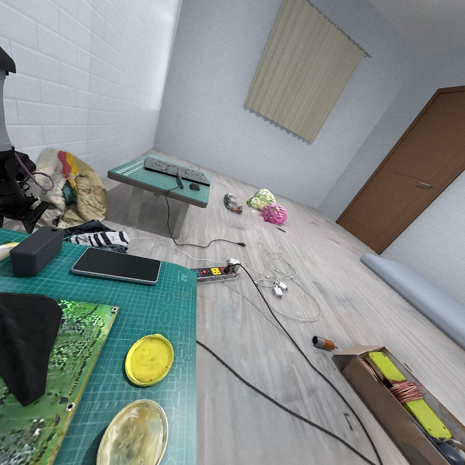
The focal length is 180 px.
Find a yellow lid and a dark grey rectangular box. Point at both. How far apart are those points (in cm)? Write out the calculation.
Yellow lid: pixel (142, 354), depth ≈ 29.6 cm
Dark grey rectangular box: pixel (37, 247), depth ≈ 31.5 cm
Gap across the image ≈ 25.8 cm
Depth gap = 31.5 - 29.6 = 1.9 cm
Total distance = sqrt(gap across the image^2 + depth gap^2) = sqrt(25.8^2 + 1.9^2) = 25.9 cm
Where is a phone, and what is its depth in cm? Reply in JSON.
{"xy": [96, 261], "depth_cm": 38.9}
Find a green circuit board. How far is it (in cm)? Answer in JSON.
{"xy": [69, 374], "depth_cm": 22.7}
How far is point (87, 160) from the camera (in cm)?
104.3
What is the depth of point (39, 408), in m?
0.196
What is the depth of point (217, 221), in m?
1.414
